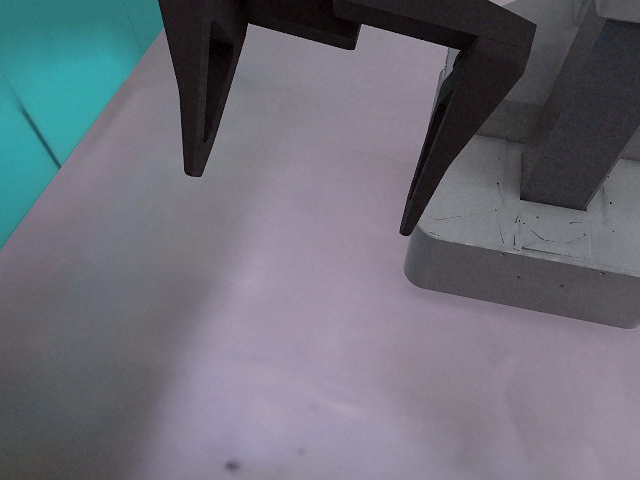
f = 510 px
Operator: Can you tell how far the surface at (x=488, y=299) is from the camera?
Robot: 103.5 cm
Operator: How much is the distance from the surface at (x=488, y=299) to the surface at (x=522, y=158)?
Robot: 29.1 cm
Operator: Camera-to-surface at (x=568, y=188) range?
Robot: 90.1 cm
Operator: If I'm looking through this camera, how far away is the surface at (x=522, y=158)?
Robot: 100.3 cm
Operator: The surface at (x=591, y=135) and the surface at (x=568, y=188): distance?
Robot: 12.9 cm
Operator: i need the depth for the surface at (x=526, y=165)
Robot: 95.6 cm
Operator: Give me the range from the camera to the surface at (x=591, y=135).
Robot: 79.7 cm
Operator: From this vantage point, how far off is the surface at (x=533, y=215)?
Robot: 93.2 cm
